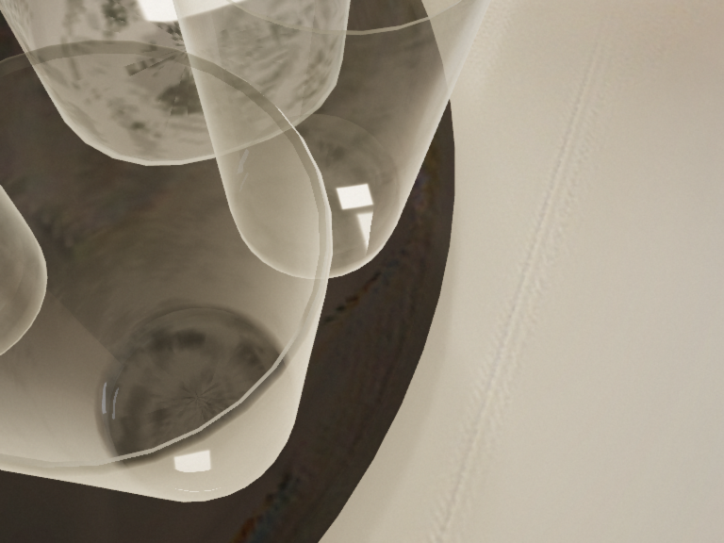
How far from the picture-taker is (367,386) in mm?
202

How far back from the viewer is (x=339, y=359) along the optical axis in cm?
21.4

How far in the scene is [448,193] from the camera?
0.222m

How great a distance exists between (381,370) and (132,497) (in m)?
0.077

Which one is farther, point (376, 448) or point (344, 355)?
point (344, 355)

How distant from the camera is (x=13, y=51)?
0.807 feet

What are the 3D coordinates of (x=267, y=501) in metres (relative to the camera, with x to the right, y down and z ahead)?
(-0.026, 0.062, 0.194)

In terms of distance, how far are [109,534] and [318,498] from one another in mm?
58

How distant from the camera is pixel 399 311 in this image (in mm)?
210

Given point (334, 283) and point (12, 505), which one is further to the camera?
point (334, 283)

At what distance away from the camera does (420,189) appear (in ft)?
0.742

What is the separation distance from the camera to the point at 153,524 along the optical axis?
19.5cm

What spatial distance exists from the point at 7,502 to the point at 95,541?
26mm

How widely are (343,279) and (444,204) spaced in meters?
0.039

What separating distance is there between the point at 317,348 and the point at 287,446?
0.100 feet

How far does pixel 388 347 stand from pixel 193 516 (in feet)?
0.232

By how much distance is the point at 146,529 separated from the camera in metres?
0.194

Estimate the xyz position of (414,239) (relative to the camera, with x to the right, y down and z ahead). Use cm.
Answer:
(1.6, -1.0, 22.0)

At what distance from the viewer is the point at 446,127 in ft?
0.757

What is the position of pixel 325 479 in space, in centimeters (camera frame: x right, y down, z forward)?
(-1.0, 5.5, 19.0)
